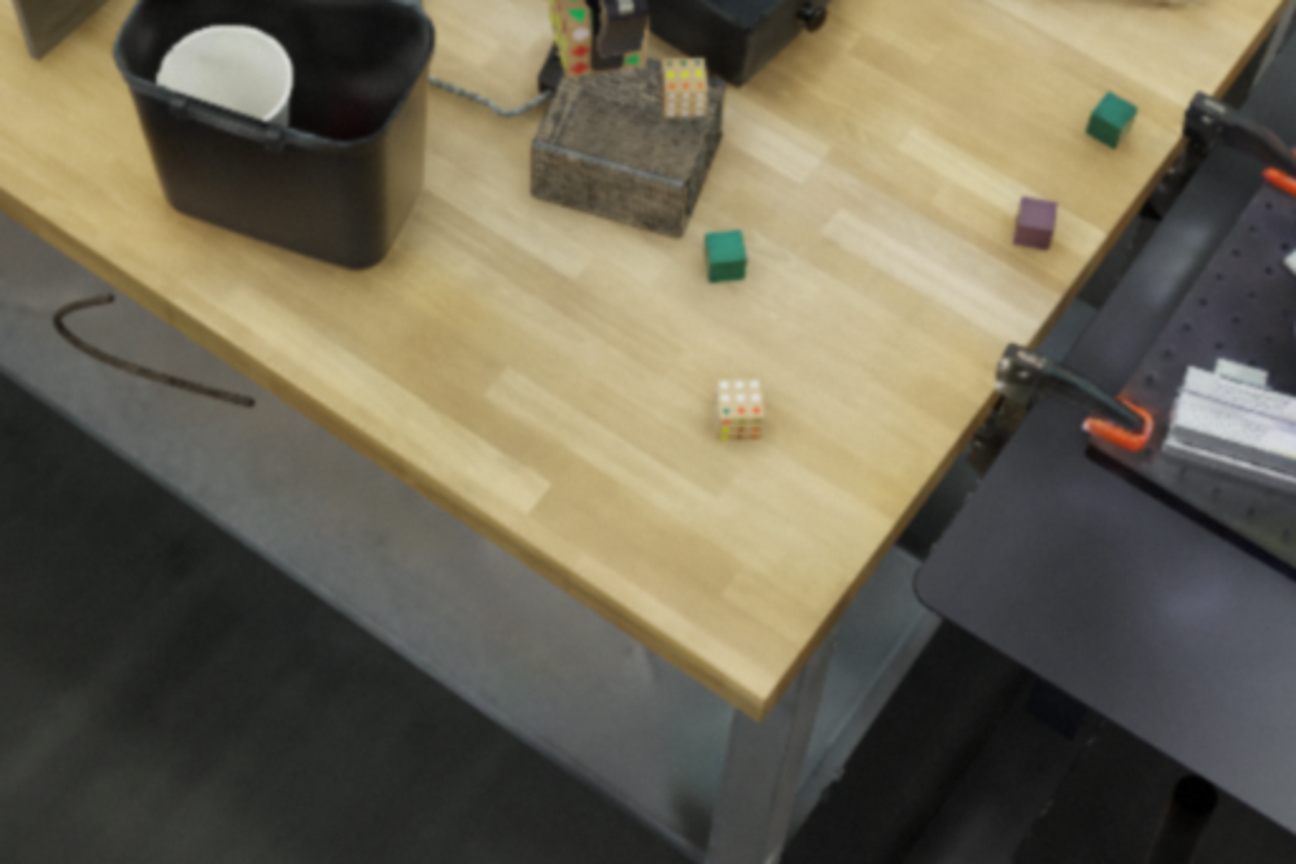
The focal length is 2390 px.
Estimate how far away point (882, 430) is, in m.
1.575
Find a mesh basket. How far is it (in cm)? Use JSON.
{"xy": [620, 145], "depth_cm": 162.8}
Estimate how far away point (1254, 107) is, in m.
1.754
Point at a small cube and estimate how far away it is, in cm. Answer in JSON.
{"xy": [746, 418], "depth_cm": 154.2}
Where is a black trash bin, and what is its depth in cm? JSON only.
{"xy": [337, 34], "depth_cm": 160.0}
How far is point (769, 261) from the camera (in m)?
1.651
